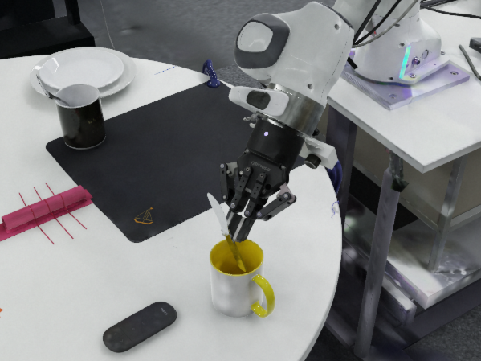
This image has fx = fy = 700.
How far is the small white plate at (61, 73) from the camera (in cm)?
157.5
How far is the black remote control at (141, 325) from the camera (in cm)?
106.8
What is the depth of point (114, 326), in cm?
105.9
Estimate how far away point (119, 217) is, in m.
1.25
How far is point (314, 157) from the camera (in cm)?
104.3
